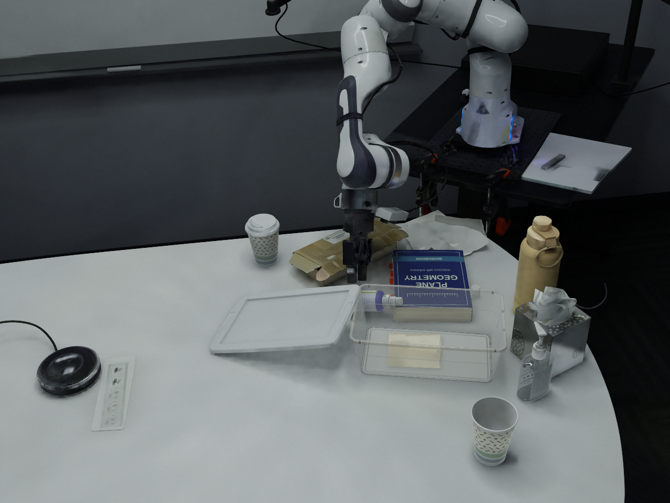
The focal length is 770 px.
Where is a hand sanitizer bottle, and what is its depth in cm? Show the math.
Position in the image: (539, 374)
Edges: (521, 360), (553, 365)
Span in the image = √((553 - 521)² + (365 - 360)²) = 32 px
Actual span ≈ 7.0 cm
Depth = focal length · actual span / span in the image = 770 · 7.0 / 32 = 168.4 cm
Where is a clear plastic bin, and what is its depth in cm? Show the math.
Position in the image: (462, 312)
Edges: (350, 327), (506, 337)
Span in the image = √((506 - 350)² + (337 - 327)²) = 156 px
Actual span ≈ 33.3 cm
Depth = focal length · actual span / span in the image = 770 · 33.3 / 156 = 164.4 cm
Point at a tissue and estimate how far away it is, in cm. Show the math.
Position in the image: (549, 299)
Edges: (533, 299), (573, 311)
Span in the image = √((573 - 533)² + (311 - 299)²) = 42 px
Actual span ≈ 8.6 cm
Depth = focal length · actual span / span in the image = 770 · 8.6 / 42 = 157.7 cm
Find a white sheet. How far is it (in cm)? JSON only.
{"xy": [476, 240], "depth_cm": 206.5}
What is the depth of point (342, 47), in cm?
179.7
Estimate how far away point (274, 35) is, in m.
2.80
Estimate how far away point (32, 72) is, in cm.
276.7
